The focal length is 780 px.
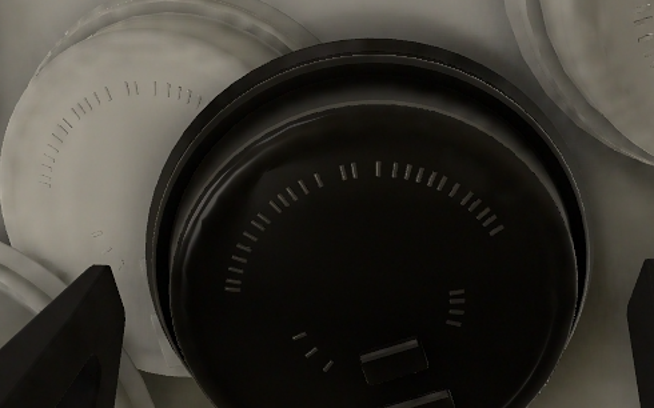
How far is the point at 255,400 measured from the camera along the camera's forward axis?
0.138 meters

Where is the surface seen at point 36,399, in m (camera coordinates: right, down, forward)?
(-0.038, 0.026, 0.104)

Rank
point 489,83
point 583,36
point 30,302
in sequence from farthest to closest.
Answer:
point 30,302 > point 489,83 > point 583,36

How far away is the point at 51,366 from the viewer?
10.8 cm

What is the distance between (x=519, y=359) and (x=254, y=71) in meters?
0.068

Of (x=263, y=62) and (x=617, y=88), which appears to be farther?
(x=263, y=62)

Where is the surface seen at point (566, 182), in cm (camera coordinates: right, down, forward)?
(4.2, -0.4, 13.6)

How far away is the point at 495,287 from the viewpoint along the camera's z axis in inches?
5.13

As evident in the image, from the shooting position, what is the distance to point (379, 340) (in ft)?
0.439

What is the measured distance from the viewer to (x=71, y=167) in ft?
0.502

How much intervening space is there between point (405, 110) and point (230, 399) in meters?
0.059

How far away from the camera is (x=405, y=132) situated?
0.121 metres

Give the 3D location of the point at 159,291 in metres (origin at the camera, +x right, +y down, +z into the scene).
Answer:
(-0.031, 0.016, 0.143)

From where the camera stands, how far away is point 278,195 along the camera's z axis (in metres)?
0.125

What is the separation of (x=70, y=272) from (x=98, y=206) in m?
0.016

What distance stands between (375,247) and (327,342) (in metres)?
0.019

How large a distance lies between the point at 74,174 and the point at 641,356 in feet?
0.357

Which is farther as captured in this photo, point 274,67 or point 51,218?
point 51,218

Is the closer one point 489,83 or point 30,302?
point 489,83

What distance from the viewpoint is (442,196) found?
125 millimetres

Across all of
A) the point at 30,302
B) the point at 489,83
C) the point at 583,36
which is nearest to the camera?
the point at 583,36

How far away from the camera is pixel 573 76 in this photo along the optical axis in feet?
0.408

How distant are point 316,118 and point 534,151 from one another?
40mm
